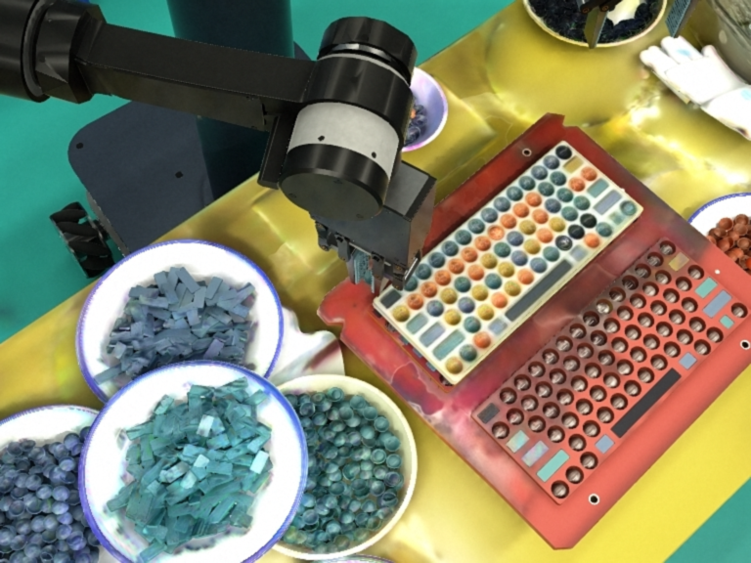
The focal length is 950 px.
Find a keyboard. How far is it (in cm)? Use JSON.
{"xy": [552, 210], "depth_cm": 99.2}
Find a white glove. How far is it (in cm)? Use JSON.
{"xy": [723, 98], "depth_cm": 112.9}
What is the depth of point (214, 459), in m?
0.918
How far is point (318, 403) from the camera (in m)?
0.972
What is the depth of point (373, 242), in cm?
75.2
